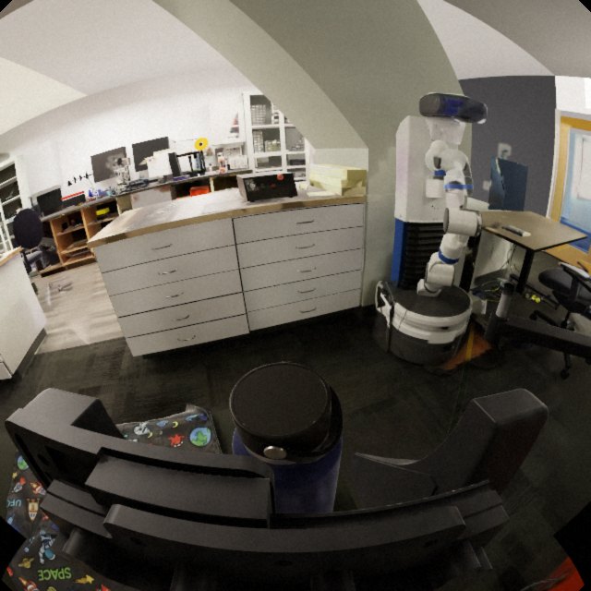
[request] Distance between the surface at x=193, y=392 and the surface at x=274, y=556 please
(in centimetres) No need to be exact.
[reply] 160 centimetres
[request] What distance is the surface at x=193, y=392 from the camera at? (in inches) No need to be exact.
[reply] 56 inches
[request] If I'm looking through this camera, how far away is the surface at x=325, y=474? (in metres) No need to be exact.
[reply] 0.18 metres
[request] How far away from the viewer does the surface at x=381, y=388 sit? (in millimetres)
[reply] 1402 millimetres
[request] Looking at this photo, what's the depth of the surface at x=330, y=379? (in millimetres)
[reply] 1490 millimetres
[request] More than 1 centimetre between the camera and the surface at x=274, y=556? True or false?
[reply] true
